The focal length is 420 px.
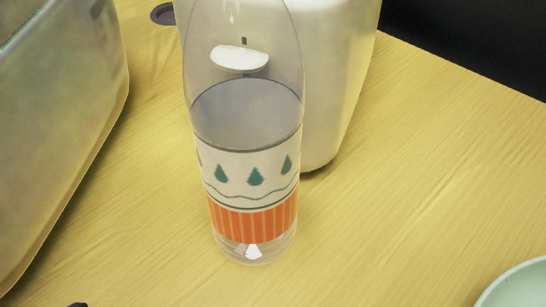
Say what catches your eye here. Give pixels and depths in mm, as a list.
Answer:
- clear plastic water bottle (234,147): 207 mm

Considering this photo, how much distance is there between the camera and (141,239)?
32.1 cm

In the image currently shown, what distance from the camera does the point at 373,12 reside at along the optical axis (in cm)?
34.5

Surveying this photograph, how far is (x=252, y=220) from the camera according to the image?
25.4 cm

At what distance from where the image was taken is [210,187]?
245mm

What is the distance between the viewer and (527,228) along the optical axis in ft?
1.063

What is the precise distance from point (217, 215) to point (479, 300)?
16.6 centimetres

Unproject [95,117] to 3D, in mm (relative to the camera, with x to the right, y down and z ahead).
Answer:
(-143, -29, 337)

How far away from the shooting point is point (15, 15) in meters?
0.236

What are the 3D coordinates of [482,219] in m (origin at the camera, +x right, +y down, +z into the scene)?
(0.164, 0.052, 0.330)

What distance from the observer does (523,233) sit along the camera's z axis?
1.054 feet

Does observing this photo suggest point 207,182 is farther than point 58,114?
No

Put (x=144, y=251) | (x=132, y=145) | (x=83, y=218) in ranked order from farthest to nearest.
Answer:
(x=132, y=145), (x=83, y=218), (x=144, y=251)

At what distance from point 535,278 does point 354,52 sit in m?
0.193

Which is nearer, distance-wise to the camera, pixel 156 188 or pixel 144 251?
pixel 144 251

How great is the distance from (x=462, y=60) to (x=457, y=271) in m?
0.332

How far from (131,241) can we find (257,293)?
0.105 metres

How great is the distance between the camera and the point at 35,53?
0.833 ft
